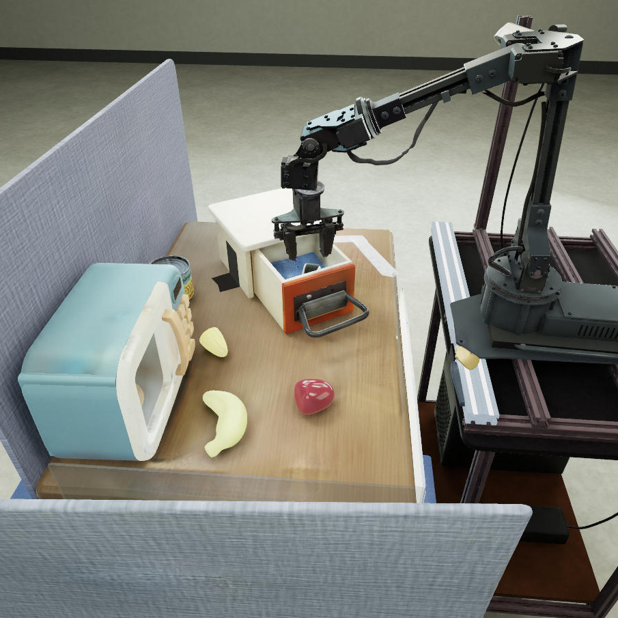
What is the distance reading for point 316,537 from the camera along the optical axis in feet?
1.371

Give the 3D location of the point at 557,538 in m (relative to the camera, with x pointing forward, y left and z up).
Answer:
(1.016, -0.472, -0.435)

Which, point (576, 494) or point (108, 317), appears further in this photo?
point (576, 494)

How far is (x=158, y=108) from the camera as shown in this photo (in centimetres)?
88.1

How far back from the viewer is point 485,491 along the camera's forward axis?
3.712 ft

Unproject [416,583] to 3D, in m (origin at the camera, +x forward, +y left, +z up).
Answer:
(0.469, -0.094, -0.239)

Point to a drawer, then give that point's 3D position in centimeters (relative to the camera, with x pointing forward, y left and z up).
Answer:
(316,297), at (75.6, -1.1, 1.7)

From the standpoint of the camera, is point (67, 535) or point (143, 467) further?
point (143, 467)

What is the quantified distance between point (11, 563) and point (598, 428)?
0.654m

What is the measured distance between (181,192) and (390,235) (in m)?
0.406

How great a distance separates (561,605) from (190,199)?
3.383 feet

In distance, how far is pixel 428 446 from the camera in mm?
1222

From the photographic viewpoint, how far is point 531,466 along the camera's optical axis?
114.2cm

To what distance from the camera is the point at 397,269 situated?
2.092 m

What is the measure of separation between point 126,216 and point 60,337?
295 millimetres

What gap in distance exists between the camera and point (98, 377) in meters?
0.509

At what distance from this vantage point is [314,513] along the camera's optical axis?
392 mm

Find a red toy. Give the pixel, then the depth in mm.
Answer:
[319,397], 634 mm

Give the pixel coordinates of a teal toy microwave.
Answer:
(121, 367)

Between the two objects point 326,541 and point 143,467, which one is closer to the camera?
point 326,541

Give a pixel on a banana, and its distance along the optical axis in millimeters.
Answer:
(234, 426), 605 millimeters
